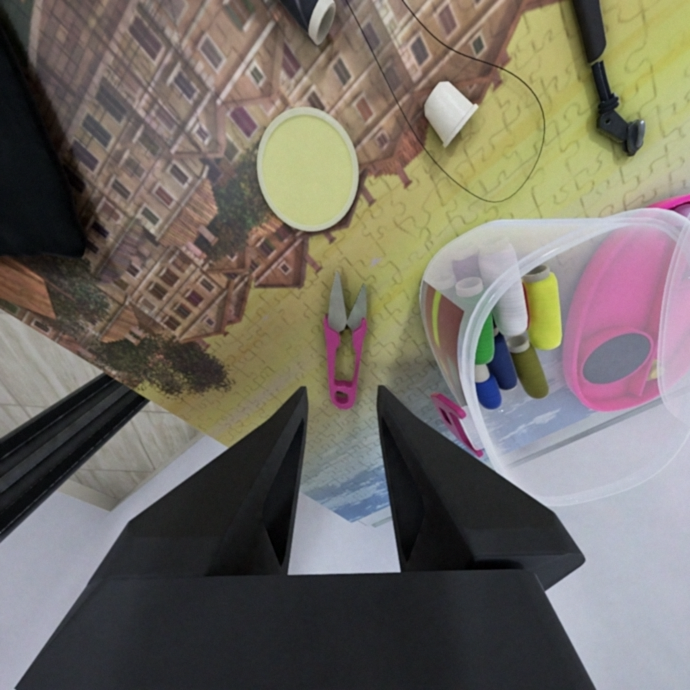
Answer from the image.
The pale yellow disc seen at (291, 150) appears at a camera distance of 10.5 cm.
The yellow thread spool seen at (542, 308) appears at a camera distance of 12.7 cm.
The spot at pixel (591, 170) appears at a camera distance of 11.3 cm.
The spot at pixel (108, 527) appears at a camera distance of 124.4 cm.
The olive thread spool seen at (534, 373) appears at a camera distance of 14.9 cm.
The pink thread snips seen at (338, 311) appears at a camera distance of 13.9 cm.
